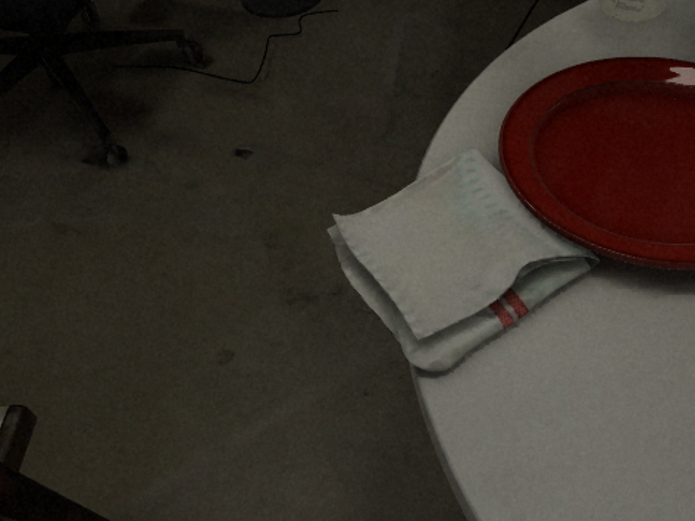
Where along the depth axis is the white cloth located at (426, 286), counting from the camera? 1.9ft
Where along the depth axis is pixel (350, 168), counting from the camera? 5.7ft
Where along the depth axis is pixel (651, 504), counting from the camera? 1.6ft
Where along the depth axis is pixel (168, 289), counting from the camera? 5.0ft
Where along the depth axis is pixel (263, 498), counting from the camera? 4.1ft
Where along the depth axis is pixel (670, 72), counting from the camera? 2.3ft
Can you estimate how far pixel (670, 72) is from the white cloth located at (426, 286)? 1.1ft
